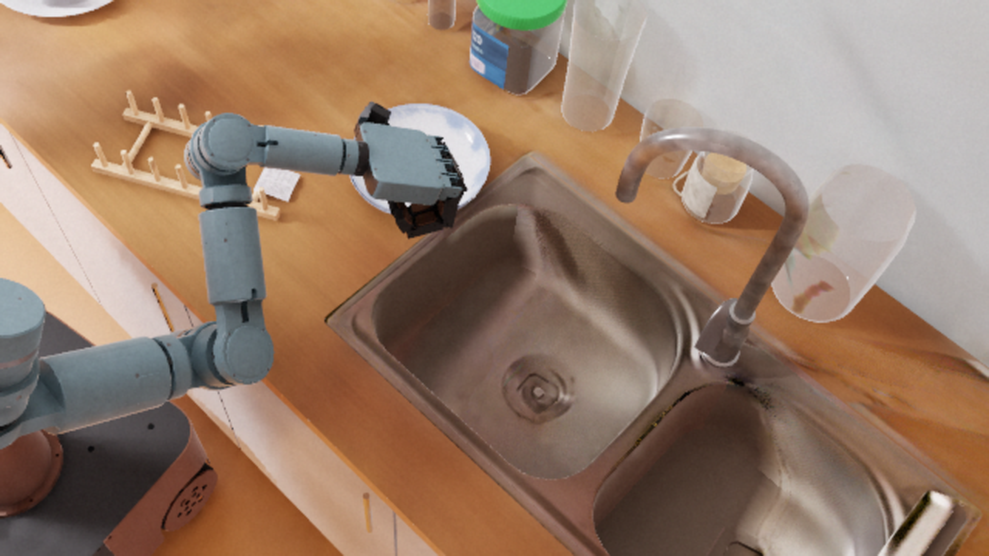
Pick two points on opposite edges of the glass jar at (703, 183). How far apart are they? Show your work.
Real size ≈ 10.2 cm
Endpoints: (683, 173), (742, 202)
Apparent size = √((742 − 683)² + (202 − 173)²) = 66 px
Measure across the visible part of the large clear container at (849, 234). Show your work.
Real size ≈ 23.1 cm
Endpoints: (807, 319), (882, 170)
Apparent size = √((882 − 807)² + (319 − 170)²) = 167 px
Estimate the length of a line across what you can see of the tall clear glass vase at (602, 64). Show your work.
Real size ≈ 8.8 cm
Endpoints: (568, 60), (628, 67)
Apparent size = √((628 − 568)² + (67 − 60)²) = 60 px
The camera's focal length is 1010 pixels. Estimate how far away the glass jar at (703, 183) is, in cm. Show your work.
Depth = focal length × real size ÷ apparent size = 1010 × 10.2 ÷ 66 = 156.1 cm
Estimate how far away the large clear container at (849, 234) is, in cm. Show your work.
Depth = focal length × real size ÷ apparent size = 1010 × 23.1 ÷ 167 = 139.7 cm
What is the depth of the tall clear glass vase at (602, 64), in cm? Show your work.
Depth = focal length × real size ÷ apparent size = 1010 × 8.8 ÷ 60 = 148.1 cm
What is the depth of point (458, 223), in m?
1.478
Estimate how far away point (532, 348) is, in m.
1.586
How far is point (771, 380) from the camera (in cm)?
138.2
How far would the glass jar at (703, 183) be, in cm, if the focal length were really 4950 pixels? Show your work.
Depth = focal length × real size ÷ apparent size = 4950 × 10.2 ÷ 66 = 765.0 cm
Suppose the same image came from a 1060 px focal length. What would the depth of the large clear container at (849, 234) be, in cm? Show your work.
Depth = focal length × real size ÷ apparent size = 1060 × 23.1 ÷ 167 = 146.6 cm
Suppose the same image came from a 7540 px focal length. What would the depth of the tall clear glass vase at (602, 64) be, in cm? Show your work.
Depth = focal length × real size ÷ apparent size = 7540 × 8.8 ÷ 60 = 1105.9 cm
